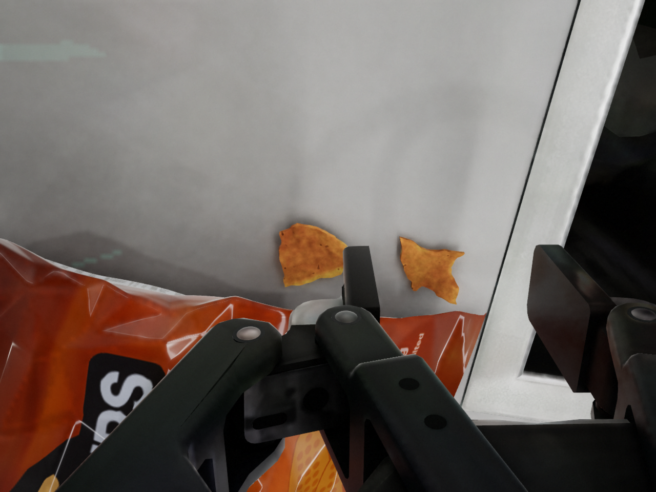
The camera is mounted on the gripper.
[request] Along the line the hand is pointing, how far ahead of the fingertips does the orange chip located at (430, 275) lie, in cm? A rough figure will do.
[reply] 3cm.
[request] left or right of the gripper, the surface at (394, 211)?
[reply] Left.
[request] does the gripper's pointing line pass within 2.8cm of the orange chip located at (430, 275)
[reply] Yes.
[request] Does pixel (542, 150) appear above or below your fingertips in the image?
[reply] Above.
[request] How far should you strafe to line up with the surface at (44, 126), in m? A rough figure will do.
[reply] Left 0.12m.
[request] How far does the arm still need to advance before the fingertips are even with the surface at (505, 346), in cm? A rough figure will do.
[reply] 3cm.
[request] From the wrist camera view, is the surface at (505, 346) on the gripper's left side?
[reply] No.
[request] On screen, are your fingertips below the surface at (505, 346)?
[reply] No.
